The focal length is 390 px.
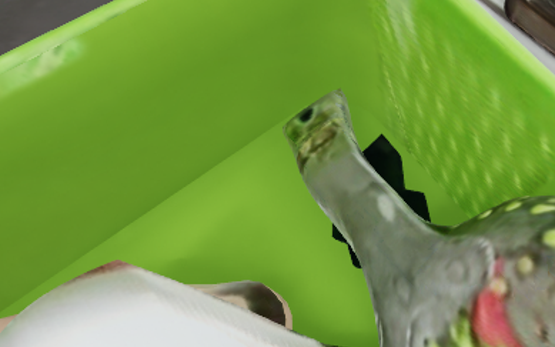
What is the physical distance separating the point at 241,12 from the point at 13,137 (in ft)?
0.120

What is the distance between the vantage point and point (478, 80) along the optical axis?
57 mm

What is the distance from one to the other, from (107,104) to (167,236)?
1.96 inches

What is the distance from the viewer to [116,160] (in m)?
0.084

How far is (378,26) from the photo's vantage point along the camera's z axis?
7.6cm

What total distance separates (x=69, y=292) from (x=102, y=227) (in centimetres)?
4.1

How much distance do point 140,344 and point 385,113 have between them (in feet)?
0.247

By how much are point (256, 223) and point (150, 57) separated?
0.055 metres

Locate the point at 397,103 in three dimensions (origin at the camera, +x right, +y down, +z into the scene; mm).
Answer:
(30, -18, 92)

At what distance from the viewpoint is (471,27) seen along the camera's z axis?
2.14 inches

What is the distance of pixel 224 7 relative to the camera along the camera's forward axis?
0.066m

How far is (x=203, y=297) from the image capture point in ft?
0.246

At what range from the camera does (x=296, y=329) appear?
3.87 inches

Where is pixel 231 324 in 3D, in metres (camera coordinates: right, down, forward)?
(-0.007, 0.028, 0.076)

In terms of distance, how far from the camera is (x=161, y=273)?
10.9 cm

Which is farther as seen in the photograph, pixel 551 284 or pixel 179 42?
pixel 179 42

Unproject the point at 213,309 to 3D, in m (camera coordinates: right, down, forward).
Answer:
(-0.010, 0.024, 0.075)

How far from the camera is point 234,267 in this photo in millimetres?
106

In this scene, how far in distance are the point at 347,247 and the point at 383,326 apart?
0.108 feet

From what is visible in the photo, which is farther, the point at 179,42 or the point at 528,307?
the point at 179,42
